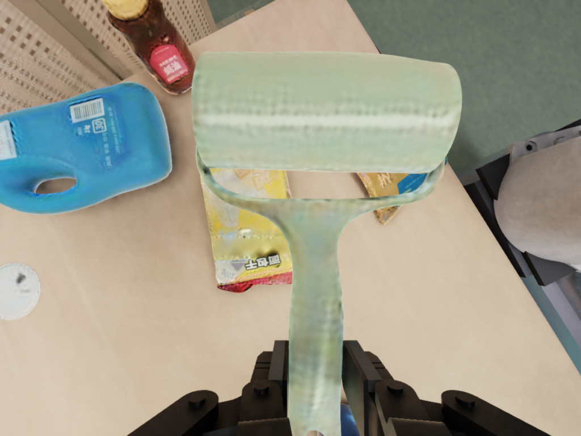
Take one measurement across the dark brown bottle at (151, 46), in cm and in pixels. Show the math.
True span ≈ 5.3 cm
Endpoints: (138, 57), (175, 28)
Span in the image = √((175 - 138)² + (57 - 28)²) = 47 px
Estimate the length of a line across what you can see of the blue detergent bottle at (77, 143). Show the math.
True span ≈ 11.7 cm
Endpoints: (66, 99), (94, 204)
Span in the image = √((94 - 66)² + (204 - 99)²) = 109 px
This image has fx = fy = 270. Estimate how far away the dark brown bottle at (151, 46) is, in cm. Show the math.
Depth = focal length · true span / span in the image = 270 · 5.3 / 47 = 30.4 cm
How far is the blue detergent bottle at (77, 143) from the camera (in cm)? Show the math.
Depth = focal length · true span / span in the image = 270 · 11.7 / 109 = 29.0 cm
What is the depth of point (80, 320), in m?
0.348
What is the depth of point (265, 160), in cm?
11.4
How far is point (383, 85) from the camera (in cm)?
9.9
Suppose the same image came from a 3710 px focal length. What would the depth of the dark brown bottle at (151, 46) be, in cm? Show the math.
Depth = focal length · true span / span in the image = 3710 · 5.3 / 47 = 418.4 cm
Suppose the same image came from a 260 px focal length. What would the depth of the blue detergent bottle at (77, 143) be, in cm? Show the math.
Depth = focal length · true span / span in the image = 260 · 11.7 / 109 = 27.9 cm
